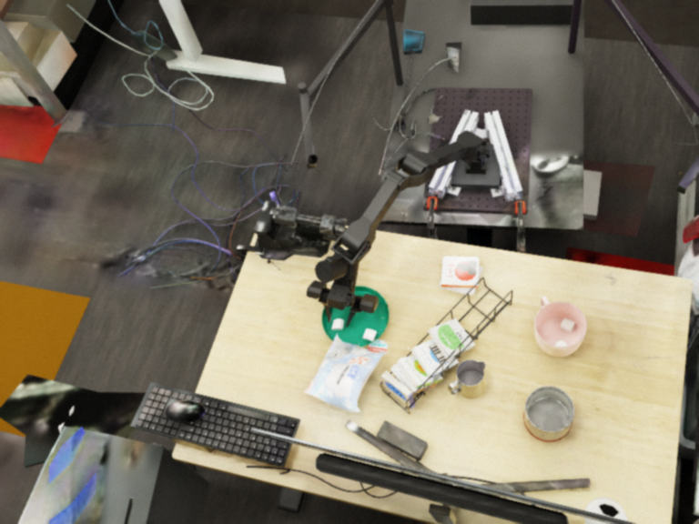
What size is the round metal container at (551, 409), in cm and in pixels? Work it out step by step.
Real size ≈ 13.5 cm
Opposite edges: (548, 385), (548, 441)
Apparent size = 441 − 385 = 56 px
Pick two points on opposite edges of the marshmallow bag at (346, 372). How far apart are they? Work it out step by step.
Real size ≈ 12.5 cm
Opposite edges: (322, 362), (365, 381)
Apparent size = √((365 − 322)² + (381 − 362)²) = 47 px
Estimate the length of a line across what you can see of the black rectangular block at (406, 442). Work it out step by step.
Real size ≈ 12.6 cm
Opposite edges: (379, 428), (424, 452)
Apparent size = √((424 − 379)² + (452 − 428)²) = 51 px
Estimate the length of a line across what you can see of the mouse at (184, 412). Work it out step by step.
Real size ≈ 10.3 cm
Opposite edges: (164, 412), (205, 412)
Apparent size = 205 − 164 = 41 px
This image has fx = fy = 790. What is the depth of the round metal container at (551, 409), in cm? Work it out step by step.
Depth = focal length × real size ÷ apparent size = 790 × 13.5 ÷ 56 = 190.4 cm
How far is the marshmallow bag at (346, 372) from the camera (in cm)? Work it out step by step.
Depth = focal length × real size ÷ apparent size = 790 × 12.5 ÷ 47 = 210.1 cm
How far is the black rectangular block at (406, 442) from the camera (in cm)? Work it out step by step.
Depth = focal length × real size ÷ apparent size = 790 × 12.6 ÷ 51 = 195.2 cm
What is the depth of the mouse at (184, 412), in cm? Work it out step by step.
Depth = focal length × real size ÷ apparent size = 790 × 10.3 ÷ 41 = 198.5 cm
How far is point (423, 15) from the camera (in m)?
2.716
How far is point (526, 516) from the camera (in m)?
1.471
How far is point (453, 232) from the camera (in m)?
3.111
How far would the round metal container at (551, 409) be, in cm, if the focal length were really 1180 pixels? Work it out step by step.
Depth = focal length × real size ÷ apparent size = 1180 × 13.5 ÷ 56 = 284.5 cm
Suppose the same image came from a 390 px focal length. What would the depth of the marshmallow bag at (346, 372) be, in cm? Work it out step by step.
Depth = focal length × real size ÷ apparent size = 390 × 12.5 ÷ 47 = 103.7 cm
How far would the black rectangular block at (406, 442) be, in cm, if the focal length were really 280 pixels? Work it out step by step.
Depth = focal length × real size ÷ apparent size = 280 × 12.6 ÷ 51 = 69.2 cm
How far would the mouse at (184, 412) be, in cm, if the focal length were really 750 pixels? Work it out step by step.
Depth = focal length × real size ÷ apparent size = 750 × 10.3 ÷ 41 = 188.4 cm
